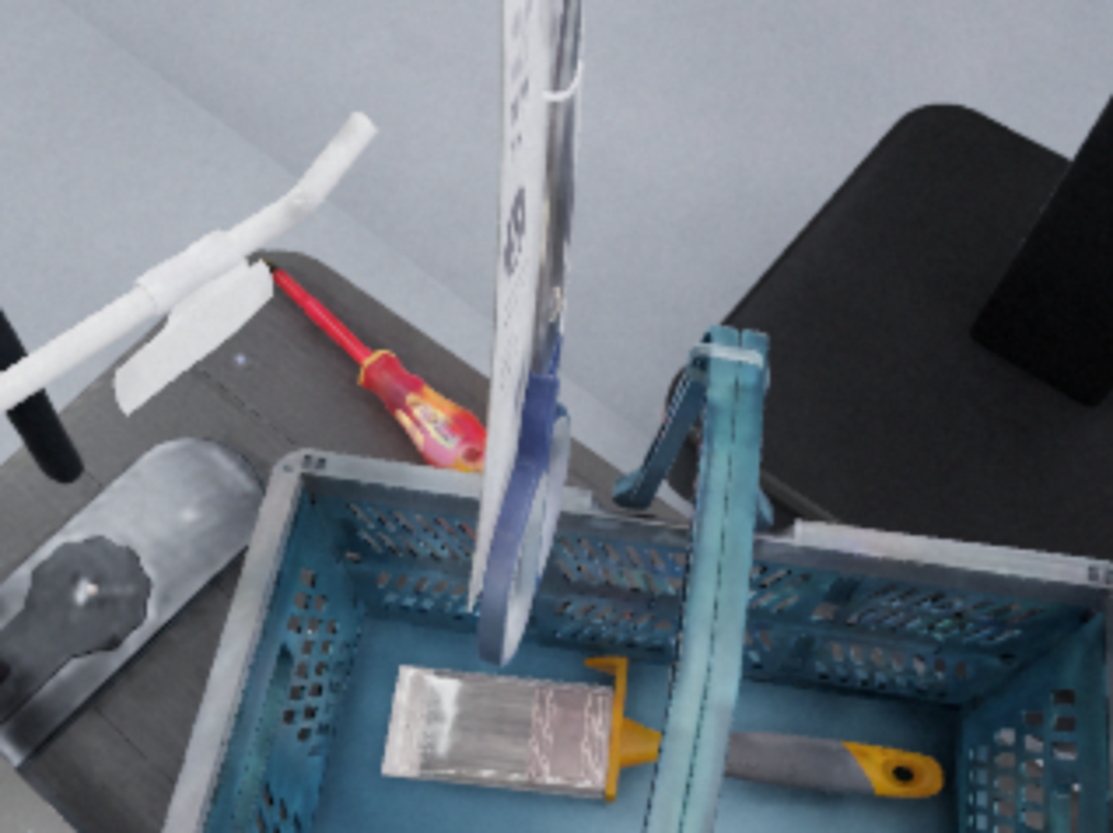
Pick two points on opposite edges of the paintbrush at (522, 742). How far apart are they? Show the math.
Real span ≈ 4.9 cm
Endpoints: (517, 790), (529, 679)
Apparent span = √((529 − 517)² + (790 − 679)²) = 112 px
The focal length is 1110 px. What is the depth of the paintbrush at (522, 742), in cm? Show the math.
Distance = focal length × real span / apparent span = 1110 × 4.9 / 112 = 48.6 cm
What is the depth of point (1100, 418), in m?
1.129
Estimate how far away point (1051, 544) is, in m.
1.077
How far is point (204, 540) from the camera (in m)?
0.550
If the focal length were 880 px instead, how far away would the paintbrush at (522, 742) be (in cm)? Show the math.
Distance = focal length × real span / apparent span = 880 × 4.9 / 112 = 38.5 cm
